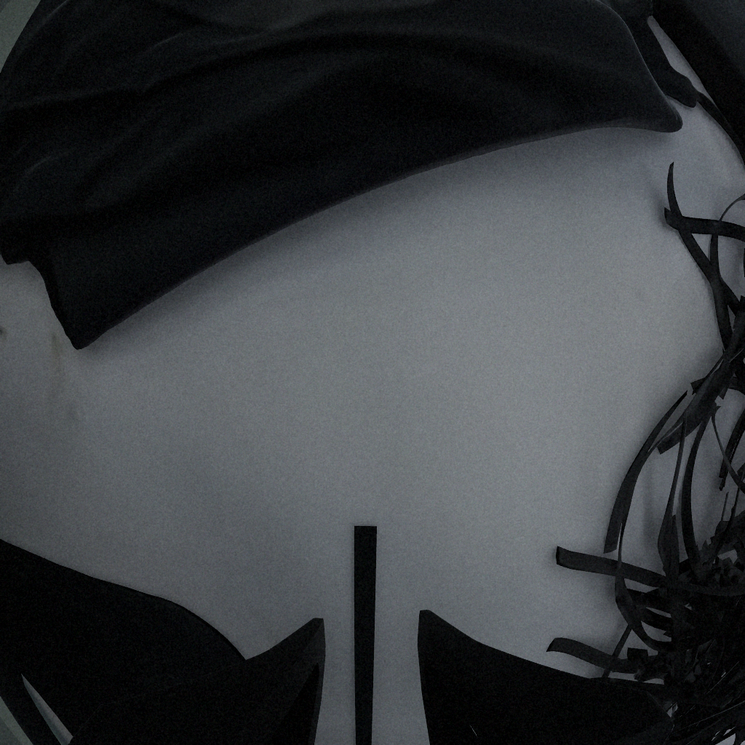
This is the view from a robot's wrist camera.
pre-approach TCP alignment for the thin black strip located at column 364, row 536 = left: 0.2 cm / up: 1.9 cm
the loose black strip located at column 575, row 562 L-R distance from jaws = right: 8.2 cm
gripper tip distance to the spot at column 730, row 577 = 21.4 cm
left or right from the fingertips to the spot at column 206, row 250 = left
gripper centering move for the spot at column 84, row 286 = left: 10.6 cm / up: 10.8 cm
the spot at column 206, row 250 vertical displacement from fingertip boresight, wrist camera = up: 11.5 cm
